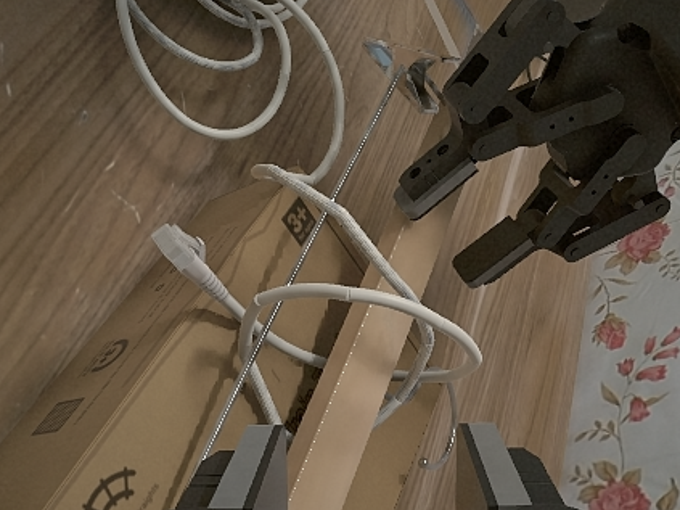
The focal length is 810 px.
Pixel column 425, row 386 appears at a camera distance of 41.9 cm.
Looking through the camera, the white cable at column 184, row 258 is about 27.5 cm away.
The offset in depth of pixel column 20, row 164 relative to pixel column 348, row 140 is -19.4 cm.
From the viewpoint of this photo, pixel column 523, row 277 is 70.6 cm away.
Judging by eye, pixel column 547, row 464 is 66.0 cm from the camera.
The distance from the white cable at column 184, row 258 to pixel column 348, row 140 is 28.0 cm.
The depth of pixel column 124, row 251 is 37.5 cm.
